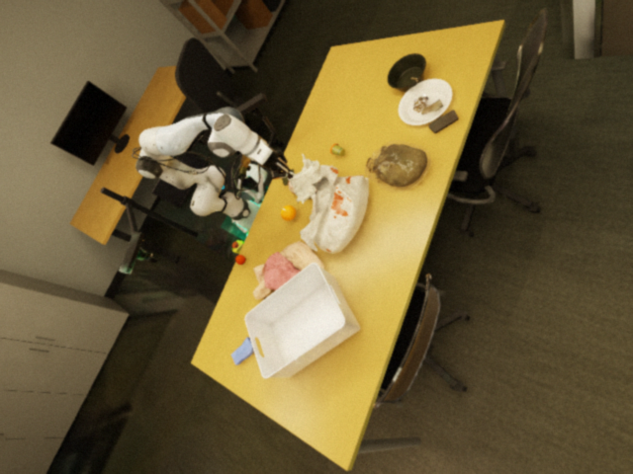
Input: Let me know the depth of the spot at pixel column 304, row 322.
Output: 1.56 metres
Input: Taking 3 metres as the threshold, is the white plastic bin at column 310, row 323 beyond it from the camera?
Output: no
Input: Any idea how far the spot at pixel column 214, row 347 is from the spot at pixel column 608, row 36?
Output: 2.60 metres
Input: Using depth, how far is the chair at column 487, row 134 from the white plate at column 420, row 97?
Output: 0.41 metres
